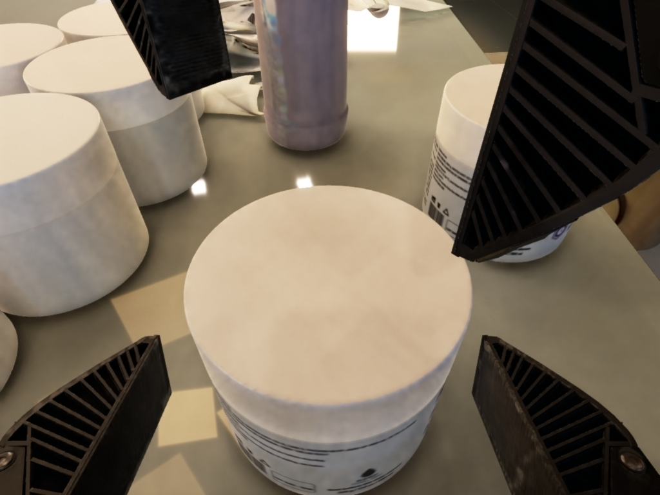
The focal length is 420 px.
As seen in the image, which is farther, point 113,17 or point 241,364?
point 113,17

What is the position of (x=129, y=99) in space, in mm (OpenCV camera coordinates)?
(-126, -93, 262)

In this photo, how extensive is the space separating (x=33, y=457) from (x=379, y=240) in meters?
0.120

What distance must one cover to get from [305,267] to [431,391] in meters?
0.059

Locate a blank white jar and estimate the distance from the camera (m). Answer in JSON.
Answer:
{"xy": [29, 262], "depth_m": 0.215}

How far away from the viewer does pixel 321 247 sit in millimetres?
158

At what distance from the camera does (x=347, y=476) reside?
0.516 feet

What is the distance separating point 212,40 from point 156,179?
0.614 feet

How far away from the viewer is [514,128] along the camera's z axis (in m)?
0.067

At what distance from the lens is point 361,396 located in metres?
0.116

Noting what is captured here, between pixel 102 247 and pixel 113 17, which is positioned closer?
pixel 102 247

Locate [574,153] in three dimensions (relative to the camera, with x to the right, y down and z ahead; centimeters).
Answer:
(3.5, -1.4, 6.0)

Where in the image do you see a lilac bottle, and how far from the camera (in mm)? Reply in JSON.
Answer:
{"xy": [300, 106], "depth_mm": 336}

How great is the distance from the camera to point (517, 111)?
0.064 metres

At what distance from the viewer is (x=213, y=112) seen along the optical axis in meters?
0.419

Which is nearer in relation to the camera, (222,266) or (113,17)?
(222,266)

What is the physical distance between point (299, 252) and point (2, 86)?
0.272 metres

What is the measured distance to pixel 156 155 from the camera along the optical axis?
0.294 metres

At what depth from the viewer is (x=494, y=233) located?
0.078 metres
